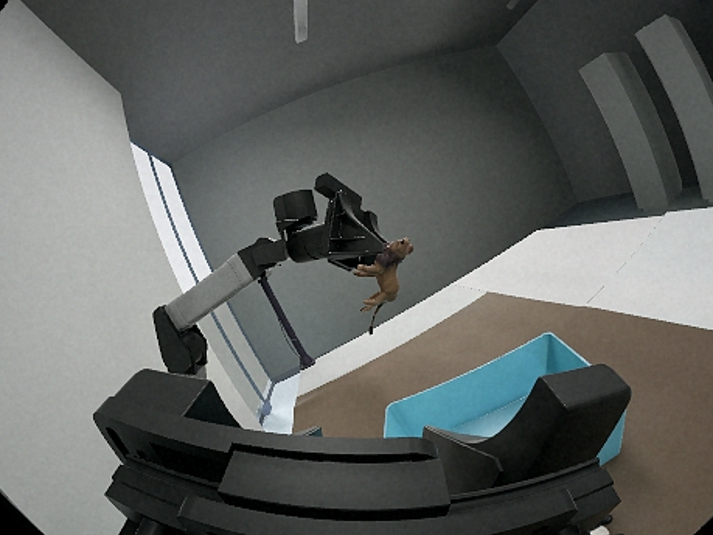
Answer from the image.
[request] Is the brown lion toy at x=384, y=276 nearer than 50 centimetres to the camera or not? (Y/N)
[reply] Y
[request] Is the spot at pixel x=660, y=403 nearer than 10 centimetres to the camera or not? (Y/N)
[reply] N
[request] Is the spot at pixel x=667, y=265 nearer than 30 centimetres to the camera or not? (Y/N)
[reply] N
[request] Is the spot at pixel x=207, y=486 nearer than 1 centimetre to the camera or not? (Y/N)
[reply] N
[request] Is the spot at pixel x=678, y=352 nearer than 11 centimetres to the camera or not? (Y/N)
[reply] N
[request] Is the spot at pixel x=370, y=423 nearer than 50 centimetres to the camera or not? (Y/N)
[reply] N
[request] From the camera, how far is the spot at pixel x=679, y=252?
[reply] 45.4 centimetres
[request] How much distance separates the camera from the spot at pixel x=566, y=339?
[reply] 53.6 centimetres
